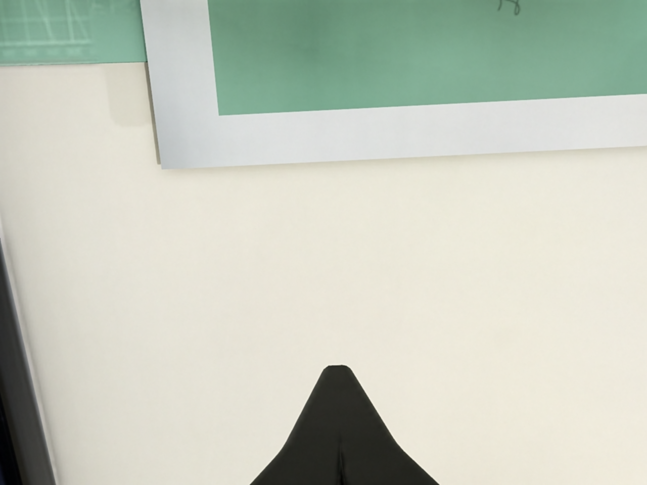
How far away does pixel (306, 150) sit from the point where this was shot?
11.5 in
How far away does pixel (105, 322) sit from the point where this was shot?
12.8 in
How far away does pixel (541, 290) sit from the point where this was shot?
12.5 in
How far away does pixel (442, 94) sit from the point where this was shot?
11.2 in
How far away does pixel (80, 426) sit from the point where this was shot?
13.5 in
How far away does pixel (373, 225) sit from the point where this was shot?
12.1 in
